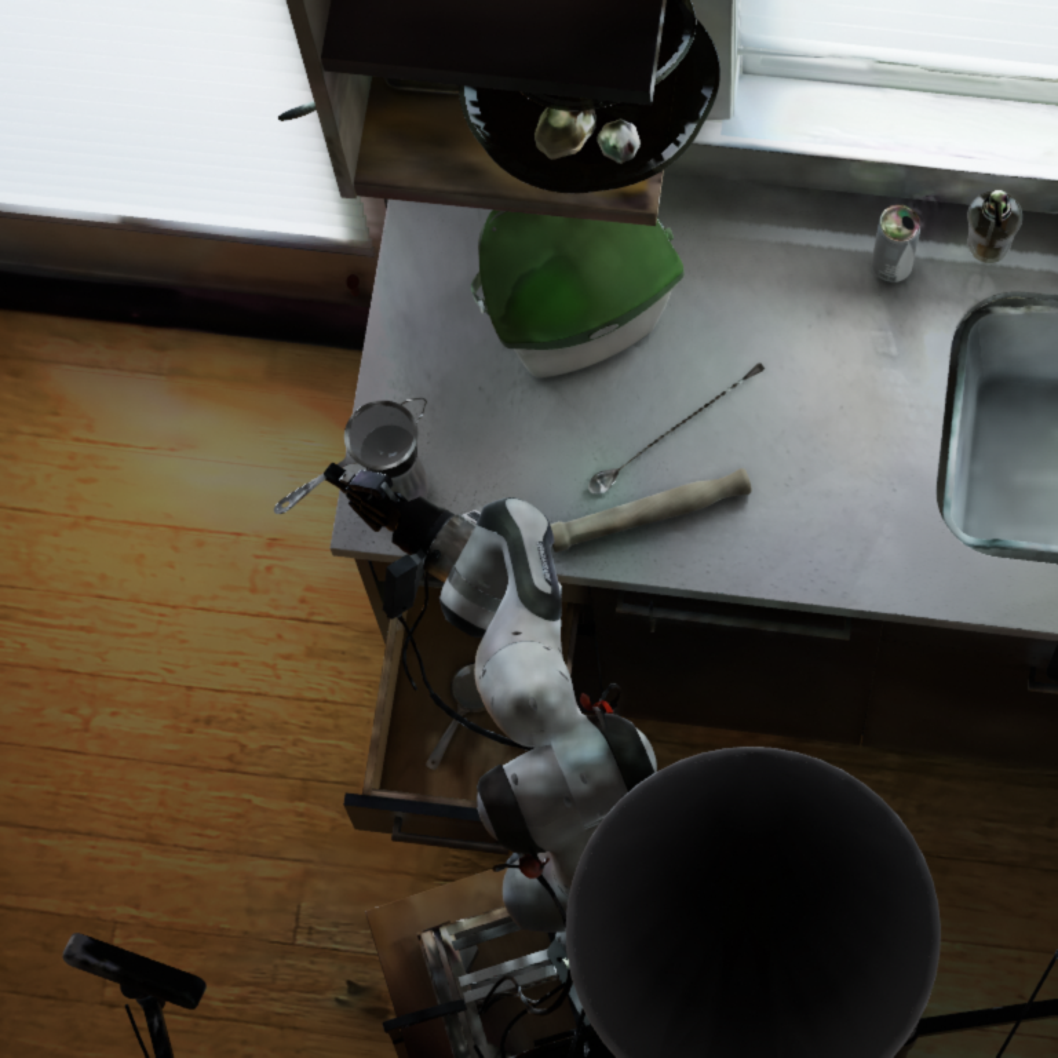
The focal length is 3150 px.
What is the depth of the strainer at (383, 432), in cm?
425.7
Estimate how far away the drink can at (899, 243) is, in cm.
453.3
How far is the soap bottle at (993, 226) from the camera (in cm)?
436.2
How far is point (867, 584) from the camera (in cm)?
435.5
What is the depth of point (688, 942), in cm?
265.9
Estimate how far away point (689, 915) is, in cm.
266.6
